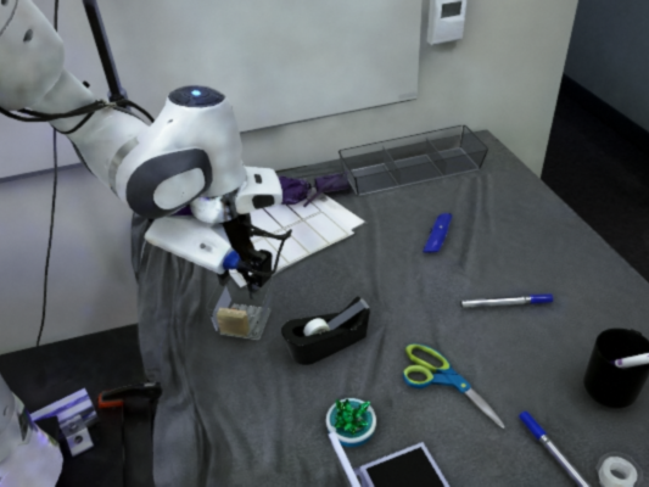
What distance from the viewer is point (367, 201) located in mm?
1397

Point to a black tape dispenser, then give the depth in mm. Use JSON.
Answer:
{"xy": [324, 336], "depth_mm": 1024}

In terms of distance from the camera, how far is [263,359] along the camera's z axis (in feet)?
3.470

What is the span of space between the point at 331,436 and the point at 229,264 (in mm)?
264

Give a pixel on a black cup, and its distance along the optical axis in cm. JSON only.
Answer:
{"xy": [611, 384], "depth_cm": 91.1}

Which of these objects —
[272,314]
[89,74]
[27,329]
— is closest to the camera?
[272,314]

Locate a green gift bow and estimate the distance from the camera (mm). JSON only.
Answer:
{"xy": [347, 416], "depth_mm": 911}

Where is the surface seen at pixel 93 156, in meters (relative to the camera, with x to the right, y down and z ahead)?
(-0.293, -0.110, 0.753)

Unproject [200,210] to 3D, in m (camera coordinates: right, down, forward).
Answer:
(-0.169, -0.045, 0.816)

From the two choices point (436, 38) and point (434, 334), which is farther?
point (436, 38)

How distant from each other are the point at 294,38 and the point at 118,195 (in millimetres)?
725

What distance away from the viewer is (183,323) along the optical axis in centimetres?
111.8

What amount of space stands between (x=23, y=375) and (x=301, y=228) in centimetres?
61.6

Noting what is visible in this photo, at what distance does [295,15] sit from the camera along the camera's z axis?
1.283 m

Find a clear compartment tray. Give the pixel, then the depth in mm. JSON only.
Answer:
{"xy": [420, 157], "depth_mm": 1519}

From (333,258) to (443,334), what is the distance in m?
0.287

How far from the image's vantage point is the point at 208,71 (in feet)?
4.282

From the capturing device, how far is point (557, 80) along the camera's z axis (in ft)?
5.179

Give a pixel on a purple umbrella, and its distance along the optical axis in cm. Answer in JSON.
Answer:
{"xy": [294, 189], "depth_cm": 137.5}

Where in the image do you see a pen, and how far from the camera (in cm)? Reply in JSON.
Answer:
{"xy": [468, 304], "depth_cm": 112.2}

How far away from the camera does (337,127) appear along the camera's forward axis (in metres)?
1.484

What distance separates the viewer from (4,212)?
1.377 m

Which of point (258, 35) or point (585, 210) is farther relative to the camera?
point (585, 210)
